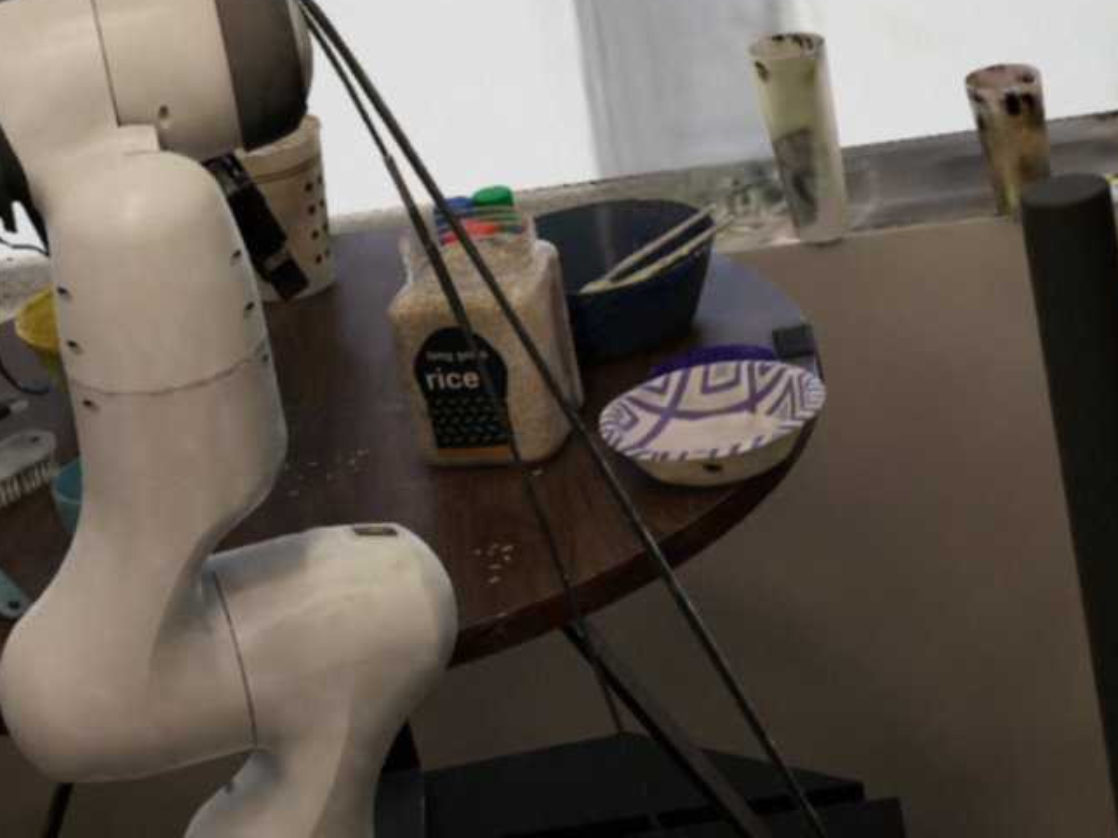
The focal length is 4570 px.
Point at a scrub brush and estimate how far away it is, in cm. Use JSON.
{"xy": [30, 458], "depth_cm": 313.0}
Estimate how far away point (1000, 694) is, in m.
4.03
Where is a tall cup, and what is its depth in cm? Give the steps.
Pixel: (816, 214)
Edges: (784, 33), (819, 241)
Apparent size = sqrt((819 - 784)^2 + (241 - 33)^2) = 211 px
Actual size: about 17.8 cm
Distance = focal length * actual size / apparent size = 4570 * 17.8 / 211 = 385.5 cm
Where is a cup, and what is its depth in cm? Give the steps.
Pixel: (991, 99)
Edges: (982, 147), (1046, 130)
Apparent size = sqrt((1046 - 982)^2 + (147 - 130)^2) = 66 px
Actual size: about 5.5 cm
Distance = focal length * actual size / apparent size = 4570 * 5.5 / 66 = 380.8 cm
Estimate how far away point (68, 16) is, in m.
2.42
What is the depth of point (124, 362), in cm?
239.2
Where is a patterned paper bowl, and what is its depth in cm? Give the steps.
Pixel: (757, 411)
Edges: (610, 445), (823, 402)
Apparent size = sqrt((823 - 610)^2 + (445 - 402)^2) = 217 px
Actual size: about 14.0 cm
Distance = focal length * actual size / apparent size = 4570 * 14.0 / 217 = 294.8 cm
